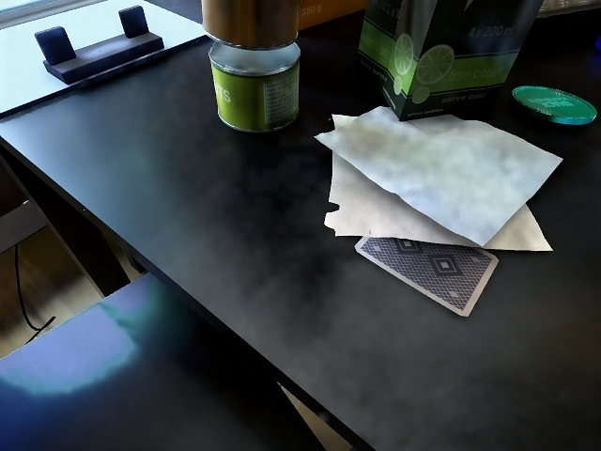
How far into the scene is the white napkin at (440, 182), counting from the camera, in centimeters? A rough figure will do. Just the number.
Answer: 31
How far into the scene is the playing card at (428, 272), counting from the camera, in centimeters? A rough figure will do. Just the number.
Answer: 26
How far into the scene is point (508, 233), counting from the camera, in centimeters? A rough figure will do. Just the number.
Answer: 28
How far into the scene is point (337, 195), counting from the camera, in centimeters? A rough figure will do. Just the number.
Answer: 31
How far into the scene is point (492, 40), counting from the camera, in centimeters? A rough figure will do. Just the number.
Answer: 34
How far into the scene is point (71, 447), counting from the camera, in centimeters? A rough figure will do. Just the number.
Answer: 44
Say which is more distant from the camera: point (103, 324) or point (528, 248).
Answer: point (103, 324)
